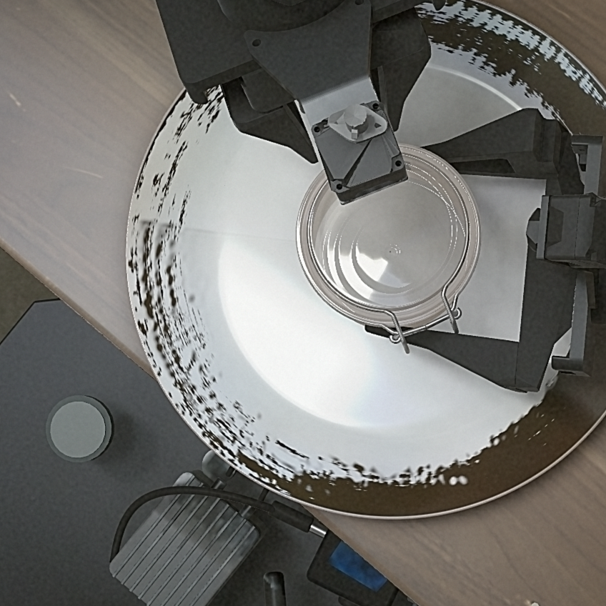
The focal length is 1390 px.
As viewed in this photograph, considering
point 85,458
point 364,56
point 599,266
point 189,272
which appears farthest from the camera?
point 85,458

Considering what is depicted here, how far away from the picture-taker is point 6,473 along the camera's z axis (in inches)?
53.41

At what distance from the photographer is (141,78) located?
71.9 centimetres

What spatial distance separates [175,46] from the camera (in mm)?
518

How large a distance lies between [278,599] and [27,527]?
0.30 m

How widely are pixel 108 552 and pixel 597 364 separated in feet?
2.53

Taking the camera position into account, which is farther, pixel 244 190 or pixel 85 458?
pixel 85 458

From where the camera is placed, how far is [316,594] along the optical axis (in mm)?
1321

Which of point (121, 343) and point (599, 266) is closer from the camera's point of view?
point (599, 266)

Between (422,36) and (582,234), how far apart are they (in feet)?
0.31

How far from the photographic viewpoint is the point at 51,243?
717 millimetres

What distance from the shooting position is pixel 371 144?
459mm

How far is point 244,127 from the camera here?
0.53m

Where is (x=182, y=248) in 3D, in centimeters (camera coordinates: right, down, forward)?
(-6.1, -2.8, 70.5)

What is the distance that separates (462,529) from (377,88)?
23.0 cm

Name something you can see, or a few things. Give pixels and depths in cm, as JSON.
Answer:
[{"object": "clear container", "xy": [396, 255], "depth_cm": 58.9}]

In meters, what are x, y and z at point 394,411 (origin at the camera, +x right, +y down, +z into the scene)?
(0.045, 0.054, 0.692)

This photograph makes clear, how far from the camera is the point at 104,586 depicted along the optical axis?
1.34 meters
